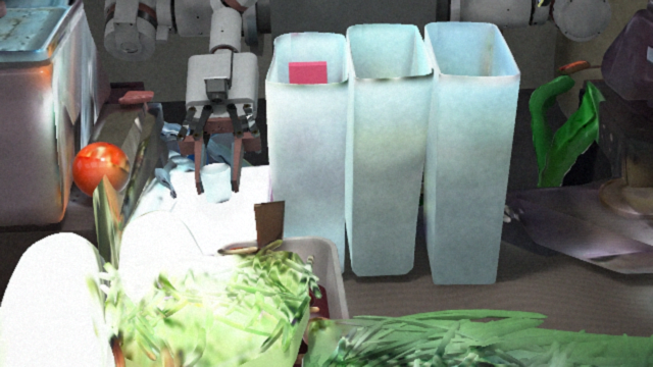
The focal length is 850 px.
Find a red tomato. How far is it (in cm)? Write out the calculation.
Position in the image: (84, 170)
Opposite edges: (72, 173), (129, 163)
Size in pixels = sqrt((129 - 72)^2 + (173 - 163)^2) = 58 px
Actual size ≈ 5.9 cm
Distance = focal length * actual size / size in pixels = 850 * 5.9 / 58 = 86.5 cm
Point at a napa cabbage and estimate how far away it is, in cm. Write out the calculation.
Position in the image: (138, 242)
Opposite edges: (120, 241), (190, 231)
Size in pixels = sqrt((190 - 120)^2 + (241 - 231)^2) = 71 px
Actual size ≈ 6.5 cm
Distance = focal length * actual size / size in pixels = 850 * 6.5 / 71 = 77.8 cm
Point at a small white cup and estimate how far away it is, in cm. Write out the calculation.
Position in the image: (217, 182)
Opposite edges: (203, 186), (230, 180)
Size in pixels = sqrt((230 - 203)^2 + (186 - 180)^2) = 28 px
Actual size ≈ 3.0 cm
Distance = focal length * actual size / size in pixels = 850 * 3.0 / 28 = 91.1 cm
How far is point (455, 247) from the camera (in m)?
0.911
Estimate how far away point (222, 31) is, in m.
1.093
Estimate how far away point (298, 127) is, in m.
0.824
